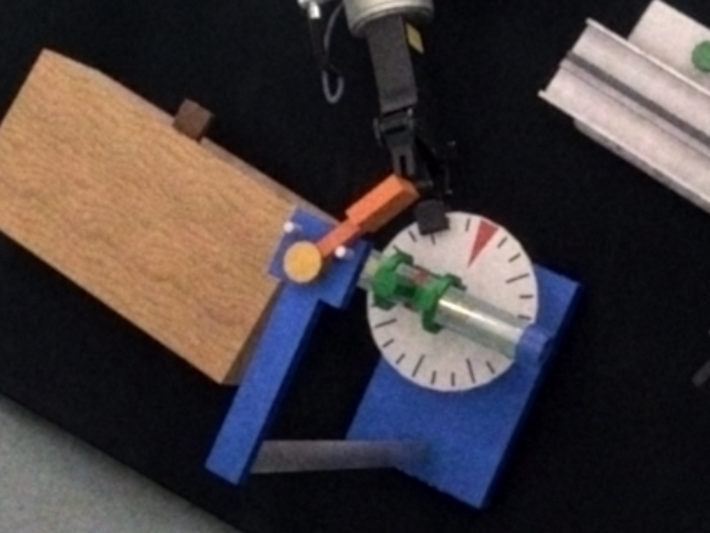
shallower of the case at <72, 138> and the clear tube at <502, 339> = clear tube
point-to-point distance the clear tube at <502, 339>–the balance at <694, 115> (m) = 0.215
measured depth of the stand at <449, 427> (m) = 1.043
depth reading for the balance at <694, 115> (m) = 0.984
